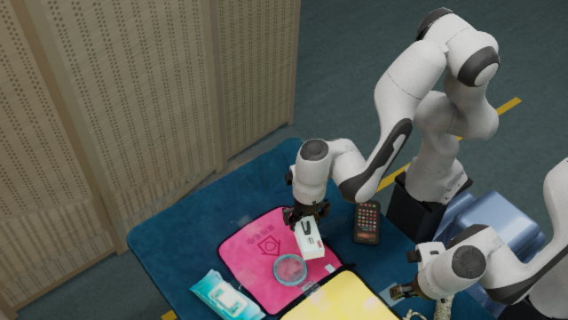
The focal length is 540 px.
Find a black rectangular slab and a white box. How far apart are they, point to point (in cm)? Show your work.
Black rectangular slab: at (368, 208), depth: about 176.4 cm
White box: at (302, 228), depth: about 155.3 cm
Difference in the image plane: about 22.6 cm
Depth difference = 176.4 - 155.3 = 21.1 cm
Total distance = sqrt(difference in the image plane^2 + depth difference^2) = sqrt(22.6^2 + 21.1^2) = 30.9 cm
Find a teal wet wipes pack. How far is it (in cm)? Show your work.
Location: (234, 302)
Opposite edges: (217, 313), (237, 290)
Apparent span = sqrt((237 - 217)^2 + (313 - 290)^2) = 30 px
Physical span: about 8.2 cm
Distance from the camera = focal length * physical span / apparent span = 540 * 8.2 / 30 = 147.6 cm
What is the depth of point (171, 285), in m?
1.573
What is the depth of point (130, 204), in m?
2.334
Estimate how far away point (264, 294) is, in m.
1.561
